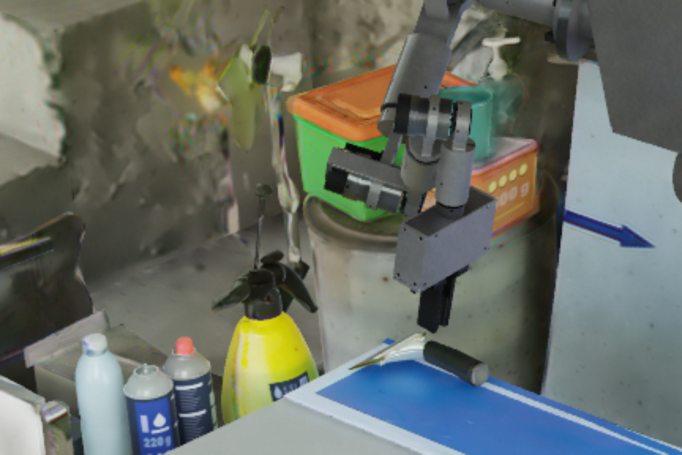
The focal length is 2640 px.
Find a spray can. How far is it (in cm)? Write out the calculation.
Location: (149, 421)
Opposite edges: (126, 412), (174, 406)
Span in the image = sqrt((174 - 126)**2 + (412 - 406)**2) = 48 px
Physical span ~ 6.4 cm
Distance from the camera = focal length * physical span / span in the image = 2640 * 6.4 / 48 = 352.0 cm
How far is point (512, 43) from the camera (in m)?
4.653
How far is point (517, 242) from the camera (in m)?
4.639
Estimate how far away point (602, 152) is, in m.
4.494
